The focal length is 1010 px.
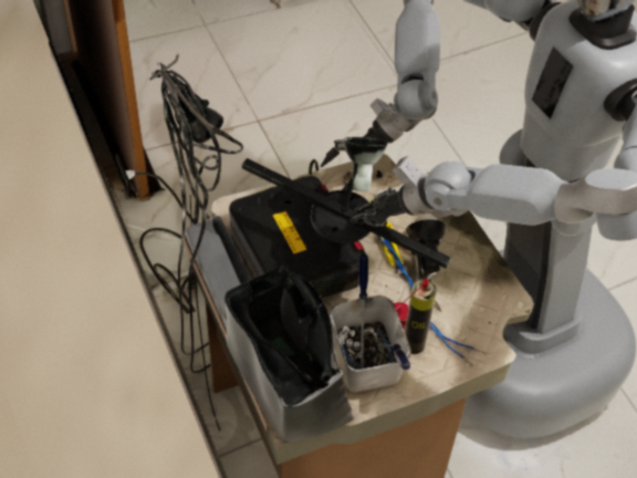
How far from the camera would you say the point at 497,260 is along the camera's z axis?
249.3 centimetres

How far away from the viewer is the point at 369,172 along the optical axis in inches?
89.37

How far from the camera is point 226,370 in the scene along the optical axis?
9.896ft

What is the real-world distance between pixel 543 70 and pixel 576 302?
85.2cm

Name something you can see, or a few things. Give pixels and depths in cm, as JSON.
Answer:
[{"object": "black bag", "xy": [280, 303], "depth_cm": 232.8}, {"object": "spray can", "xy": [427, 288], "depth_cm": 215.5}, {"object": "black cable", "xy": [205, 190], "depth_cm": 217.3}]

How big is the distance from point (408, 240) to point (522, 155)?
456 mm

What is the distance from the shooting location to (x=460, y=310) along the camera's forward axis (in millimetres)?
2392

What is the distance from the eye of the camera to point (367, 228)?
7.338 ft

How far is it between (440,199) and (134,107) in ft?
5.082

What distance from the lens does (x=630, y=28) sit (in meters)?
2.104

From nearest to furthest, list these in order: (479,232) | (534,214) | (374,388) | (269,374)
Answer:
1. (534,214)
2. (269,374)
3. (374,388)
4. (479,232)

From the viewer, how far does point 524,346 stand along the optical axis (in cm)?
287.1

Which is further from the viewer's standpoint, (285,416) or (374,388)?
(374,388)

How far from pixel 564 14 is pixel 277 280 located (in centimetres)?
83.3

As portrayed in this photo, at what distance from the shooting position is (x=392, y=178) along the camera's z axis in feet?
8.718

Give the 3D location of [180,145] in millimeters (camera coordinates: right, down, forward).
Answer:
(-313, -212, 2302)

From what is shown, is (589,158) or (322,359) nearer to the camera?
(322,359)

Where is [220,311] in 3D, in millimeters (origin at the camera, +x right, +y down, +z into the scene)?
(-226, 167, 2342)
